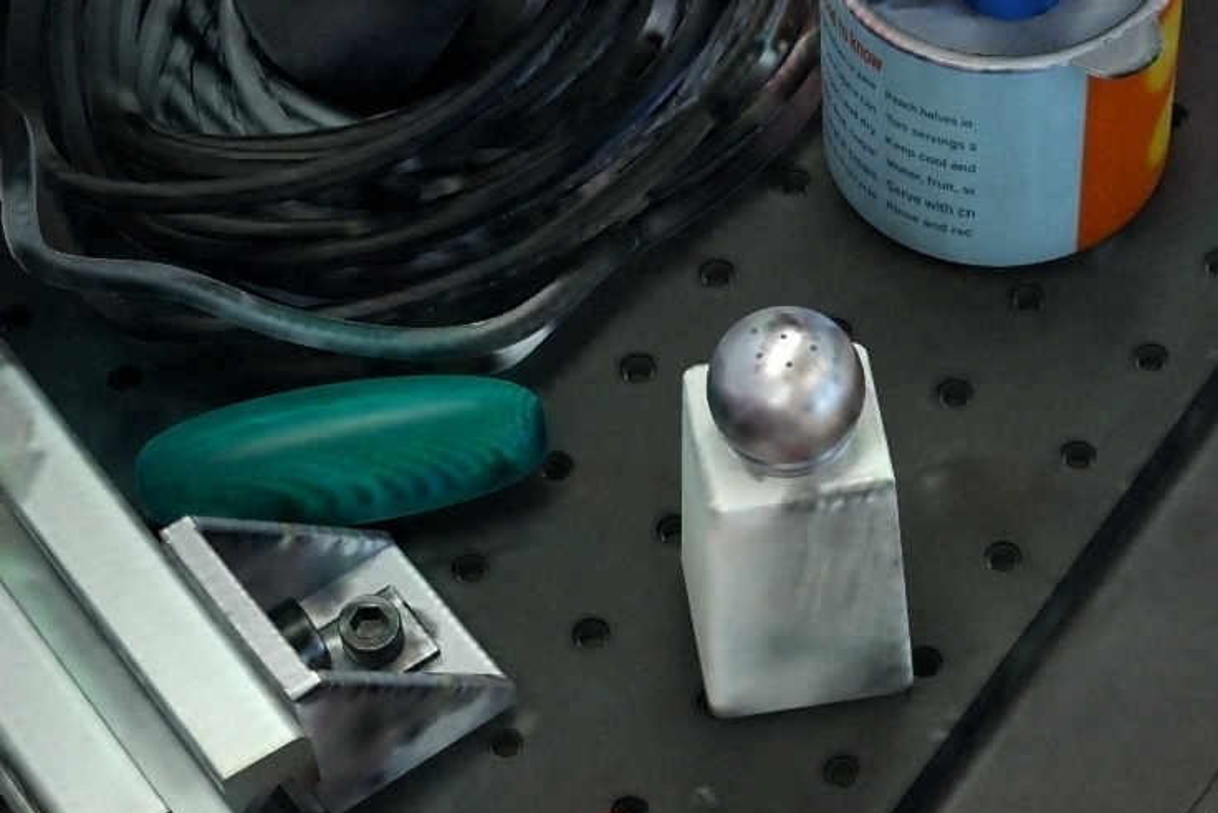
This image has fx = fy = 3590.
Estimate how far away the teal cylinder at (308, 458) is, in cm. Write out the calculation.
True span: about 7.0 cm
Endpoints: (135, 483), (547, 425)
Span in pixels = sqrt((547 - 135)^2 + (483 - 425)^2) = 416 px
Distance = focal length * true span / span in pixels = 3590 * 7.0 / 416 = 60.4 cm
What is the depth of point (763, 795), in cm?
59.3
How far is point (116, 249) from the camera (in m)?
0.657
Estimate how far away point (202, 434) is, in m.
0.605
